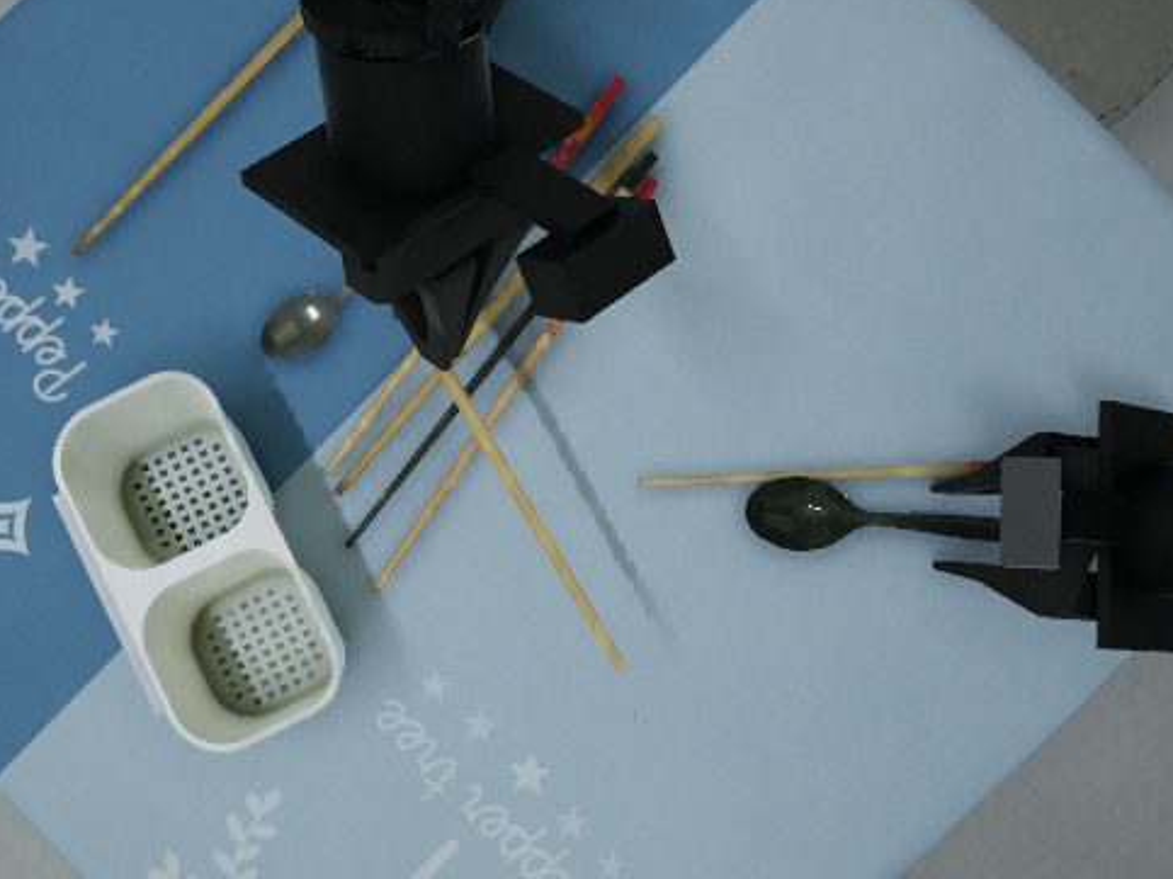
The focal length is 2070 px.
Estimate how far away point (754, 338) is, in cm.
97.1
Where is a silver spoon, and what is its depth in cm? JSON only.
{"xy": [297, 336], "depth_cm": 97.0}
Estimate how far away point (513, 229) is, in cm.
72.3
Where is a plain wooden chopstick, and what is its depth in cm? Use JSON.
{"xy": [418, 399], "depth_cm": 96.3}
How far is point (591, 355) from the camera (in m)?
0.971
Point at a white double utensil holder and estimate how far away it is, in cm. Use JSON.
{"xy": [151, 583], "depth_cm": 84.1}
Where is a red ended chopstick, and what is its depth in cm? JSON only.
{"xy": [462, 394], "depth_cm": 78.7}
